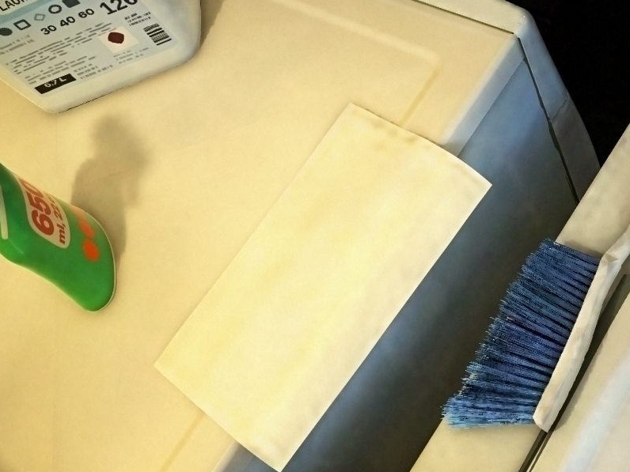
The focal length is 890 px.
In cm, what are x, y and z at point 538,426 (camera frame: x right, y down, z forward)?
(17.4, 14.9, 69.5)

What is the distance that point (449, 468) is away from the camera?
708 millimetres

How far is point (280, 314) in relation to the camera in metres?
0.729

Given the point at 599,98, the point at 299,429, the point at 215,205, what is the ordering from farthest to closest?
1. the point at 599,98
2. the point at 215,205
3. the point at 299,429

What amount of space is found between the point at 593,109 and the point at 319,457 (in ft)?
4.139

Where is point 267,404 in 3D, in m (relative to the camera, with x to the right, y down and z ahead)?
(-0.038, 0.133, 0.701)

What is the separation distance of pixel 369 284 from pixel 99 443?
0.271 m

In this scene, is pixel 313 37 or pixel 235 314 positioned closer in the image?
pixel 235 314

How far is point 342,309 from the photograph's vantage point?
0.710 meters

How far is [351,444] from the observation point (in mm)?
858

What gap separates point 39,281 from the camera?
0.861m

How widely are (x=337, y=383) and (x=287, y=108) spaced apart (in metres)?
0.265

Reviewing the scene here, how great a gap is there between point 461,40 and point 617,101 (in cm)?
117.3

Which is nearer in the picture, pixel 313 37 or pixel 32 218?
pixel 32 218

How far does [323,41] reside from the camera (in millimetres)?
837

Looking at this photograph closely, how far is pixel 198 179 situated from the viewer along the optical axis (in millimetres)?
831

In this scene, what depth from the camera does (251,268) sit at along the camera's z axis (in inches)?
30.07

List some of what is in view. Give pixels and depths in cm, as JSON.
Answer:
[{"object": "blue brush", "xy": [544, 390], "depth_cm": 66.7}, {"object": "green spray bottle", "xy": [35, 233], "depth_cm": 73.7}, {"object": "white sheet", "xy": [339, 285], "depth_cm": 71.8}]
